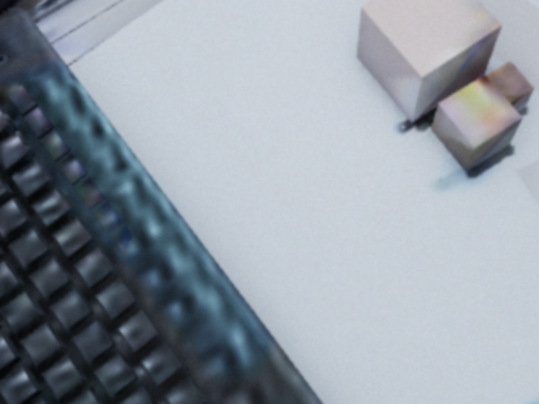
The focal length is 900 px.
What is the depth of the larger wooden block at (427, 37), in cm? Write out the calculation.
Real size ≈ 6.9 cm
Opposite edges: (372, 74), (480, 2)
Apparent size = √((480 − 372)² + (74 − 2)²) = 130 px
Distance from the camera = focal length × real size / apparent size = 900 × 6.9 / 130 = 47.8 cm
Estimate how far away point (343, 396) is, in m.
0.423
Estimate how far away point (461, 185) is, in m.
0.464
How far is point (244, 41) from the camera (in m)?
0.505
